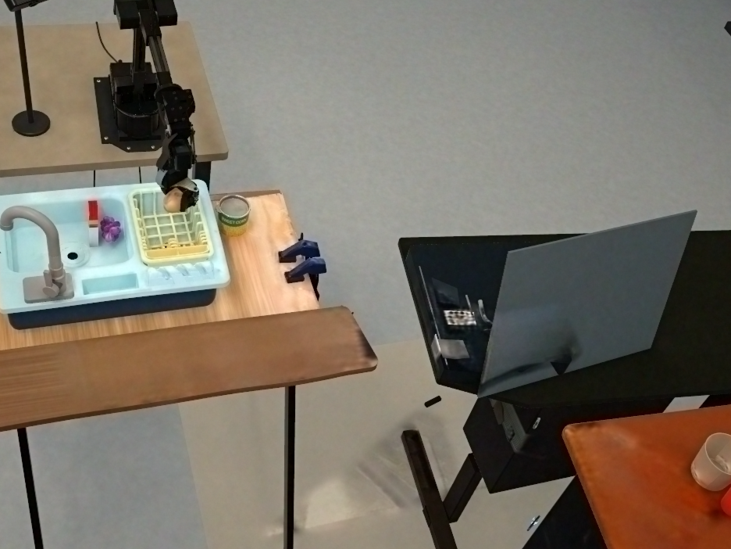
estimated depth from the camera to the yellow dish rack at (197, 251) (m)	1.68
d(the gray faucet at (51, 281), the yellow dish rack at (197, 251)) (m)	0.27
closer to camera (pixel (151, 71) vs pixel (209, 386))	pixel (209, 386)
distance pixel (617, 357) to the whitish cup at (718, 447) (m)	0.29
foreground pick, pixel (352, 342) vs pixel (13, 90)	pixel (352, 342)
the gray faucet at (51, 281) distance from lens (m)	1.50
